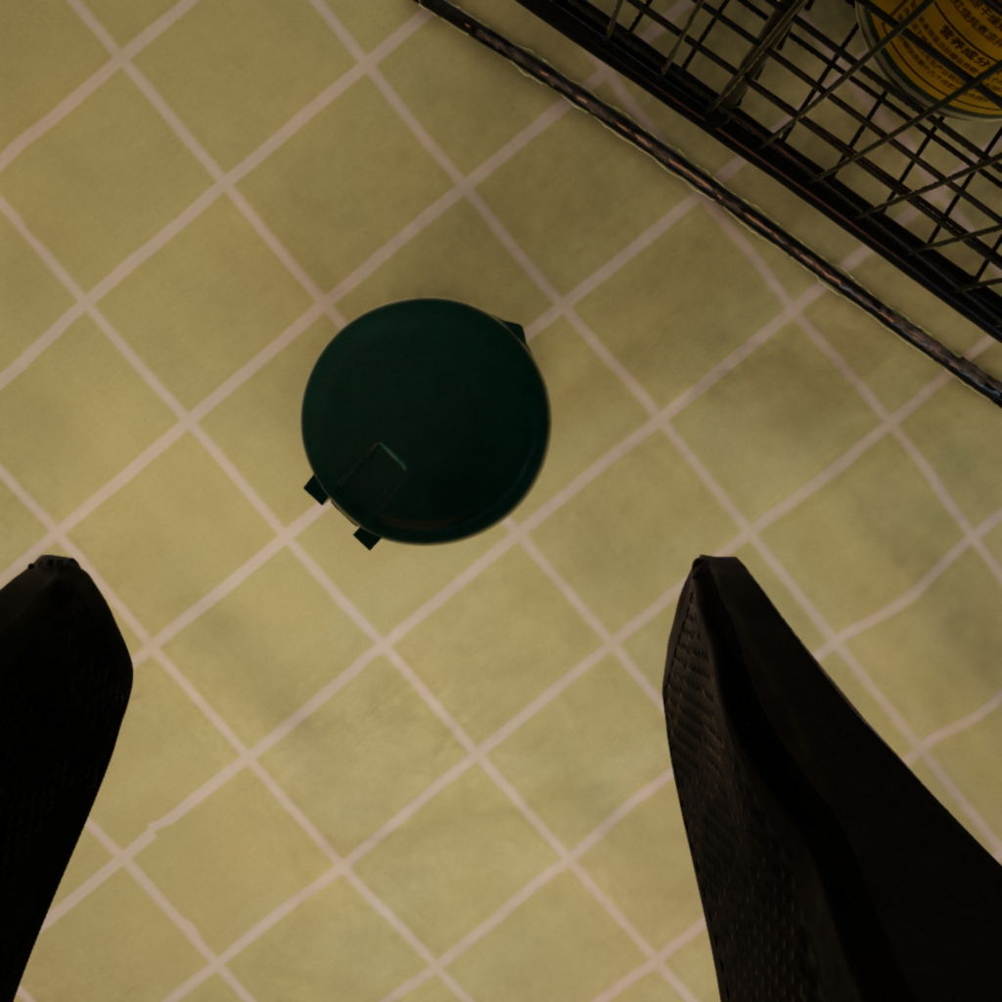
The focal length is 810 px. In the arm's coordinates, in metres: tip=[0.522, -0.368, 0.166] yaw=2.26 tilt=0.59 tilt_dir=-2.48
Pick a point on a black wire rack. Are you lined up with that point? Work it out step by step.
Black wire rack: at (590, 29)
Spot straight below the gripper: (443, 512)
Gap right in the image ≈ 0.033 m
Gap up in the image ≈ 0.103 m
Image right, in the arm's axes = (cos(yaw), sin(yaw)) = (cos(2.26), sin(2.26)) = (-0.636, 0.772)
Image up, in the arm's axes = (-sin(yaw), cos(yaw)) = (-0.772, -0.636)
Move = gap right · image right + gap up · image up = 0.033 · (-0.636, 0.772) + 0.103 · (-0.772, -0.636) = (-0.101, -0.040) m
Target = tip + move = (0.522, -0.368) + (-0.101, -0.040) = (0.421, -0.408) m
Distance to move = √((-0.101)² + (-0.040)²) = 0.109 m
Lined up (within 0.02 m)? 0.109 ≥ 0.02, so no
